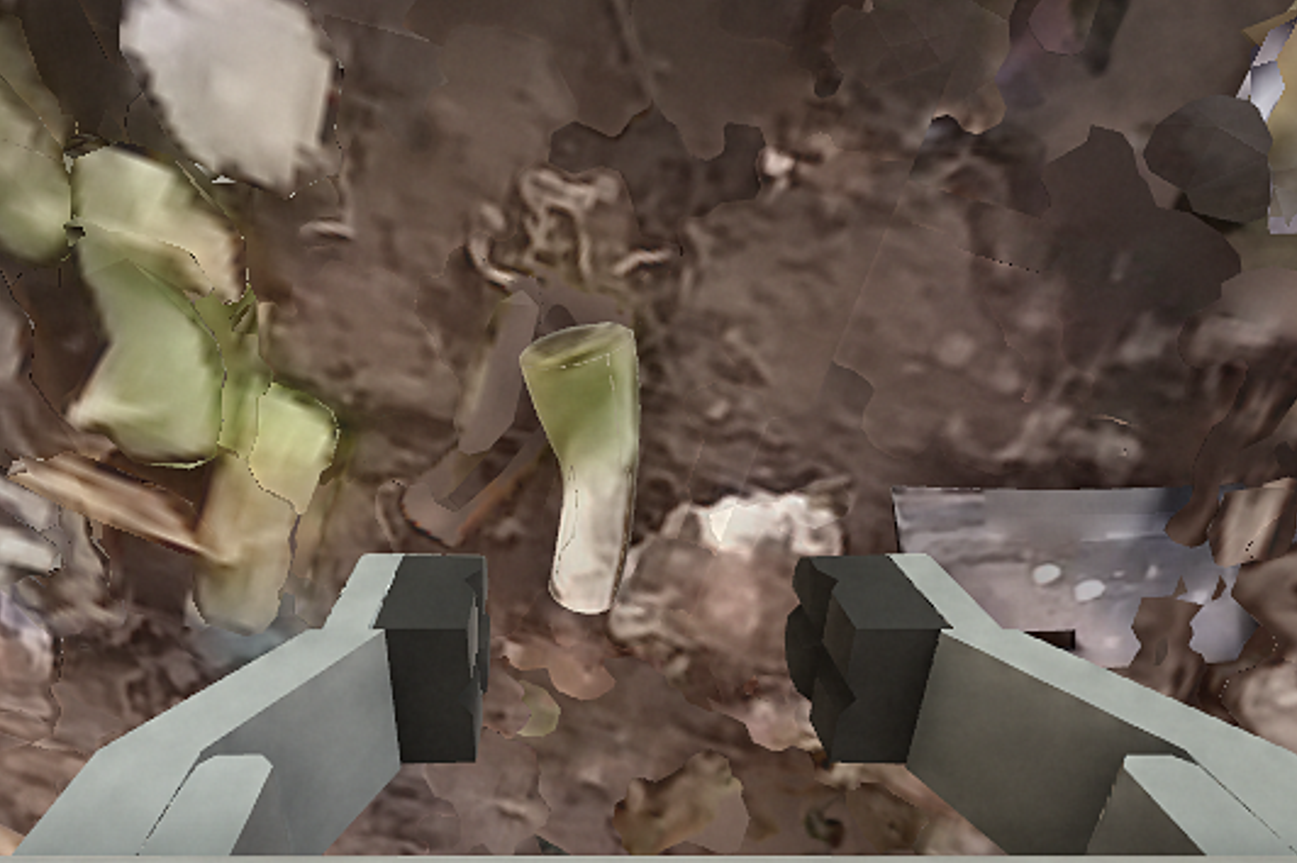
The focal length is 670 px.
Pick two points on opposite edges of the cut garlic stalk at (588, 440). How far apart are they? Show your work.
Physical span ≈ 5.5 cm
Endpoints: (574, 327), (610, 606)
Apparent span = √((610 - 574)² + (606 - 327)²) = 281 px
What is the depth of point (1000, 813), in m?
0.064
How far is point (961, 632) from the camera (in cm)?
6.6
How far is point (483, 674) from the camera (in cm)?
8.2
